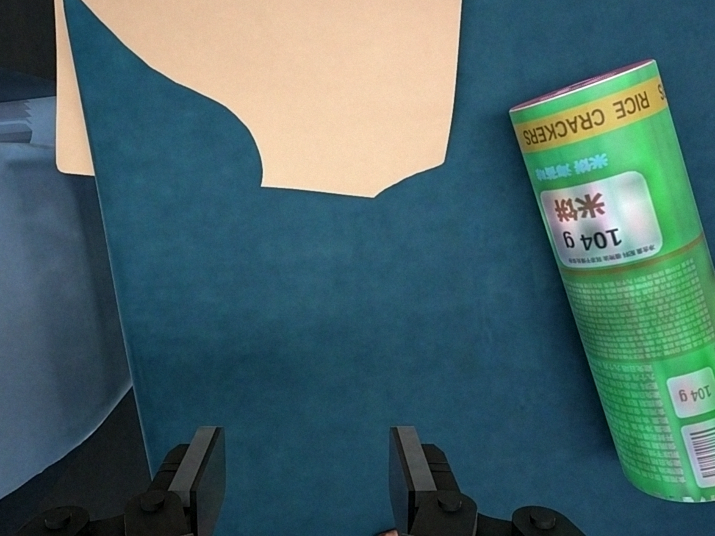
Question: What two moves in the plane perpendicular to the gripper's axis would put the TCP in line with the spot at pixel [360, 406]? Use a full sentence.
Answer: The gripper should go 0.025 metres to the right and 0.053 metres down.

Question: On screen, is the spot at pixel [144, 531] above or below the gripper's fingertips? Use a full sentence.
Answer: In the image, the spot at pixel [144, 531] is below the gripper's fingertips.

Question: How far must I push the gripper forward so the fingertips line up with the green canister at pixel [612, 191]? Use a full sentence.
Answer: In the pointing direction, the distance still to close between the jaws and the green canister is 0.100 metres.

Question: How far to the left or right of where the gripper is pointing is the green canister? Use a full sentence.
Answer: To line the gripper up with the green canister, it needs to move 0.128 metres to the right.

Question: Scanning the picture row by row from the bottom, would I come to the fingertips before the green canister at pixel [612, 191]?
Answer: Yes.

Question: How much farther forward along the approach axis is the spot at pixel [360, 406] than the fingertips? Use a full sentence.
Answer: Depth-wise, along the approach, the spot at pixel [360, 406] lies in front of the fingers by 0.163 metres.

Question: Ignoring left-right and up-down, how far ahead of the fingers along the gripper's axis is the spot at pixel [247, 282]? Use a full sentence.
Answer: The along-axis distance from the fingertips to the spot at pixel [247, 282] works out to 0.163 metres.

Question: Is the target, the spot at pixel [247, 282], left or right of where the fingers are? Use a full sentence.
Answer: From the hand's current position, the spot at pixel [247, 282] is to the left.

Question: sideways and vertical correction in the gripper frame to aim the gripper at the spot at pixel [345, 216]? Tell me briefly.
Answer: Go 0.016 metres to the right and 0.053 metres up.

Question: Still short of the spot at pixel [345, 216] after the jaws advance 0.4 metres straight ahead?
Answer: no

